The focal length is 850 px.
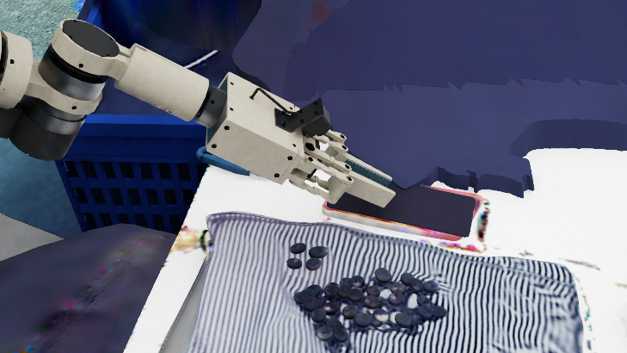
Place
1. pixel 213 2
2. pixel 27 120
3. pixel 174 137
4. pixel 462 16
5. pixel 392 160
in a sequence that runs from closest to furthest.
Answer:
1. pixel 27 120
2. pixel 392 160
3. pixel 462 16
4. pixel 174 137
5. pixel 213 2

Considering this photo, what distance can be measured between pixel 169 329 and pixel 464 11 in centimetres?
54.6

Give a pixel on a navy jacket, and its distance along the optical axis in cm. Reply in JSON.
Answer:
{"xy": [482, 127], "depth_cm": 95.8}

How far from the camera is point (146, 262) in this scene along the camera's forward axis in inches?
35.51

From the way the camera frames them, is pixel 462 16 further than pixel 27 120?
Yes

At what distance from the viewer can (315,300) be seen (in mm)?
766

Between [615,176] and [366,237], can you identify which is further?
[615,176]

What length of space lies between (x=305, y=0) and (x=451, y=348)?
53.6 cm

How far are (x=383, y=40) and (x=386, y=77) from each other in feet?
0.18

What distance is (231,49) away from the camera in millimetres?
2152

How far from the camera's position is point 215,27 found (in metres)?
2.12

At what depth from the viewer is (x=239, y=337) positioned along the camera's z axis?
28.91 inches

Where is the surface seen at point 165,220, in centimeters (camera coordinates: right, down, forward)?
(-29.3, 8.8, 169.2)

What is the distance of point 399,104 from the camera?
3.231 feet

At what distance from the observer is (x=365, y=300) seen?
769 millimetres

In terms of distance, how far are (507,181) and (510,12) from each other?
25.9cm

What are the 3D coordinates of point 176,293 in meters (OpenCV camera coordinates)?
(-0.128, 0.109, 0.802)

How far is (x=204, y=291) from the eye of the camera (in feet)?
2.54
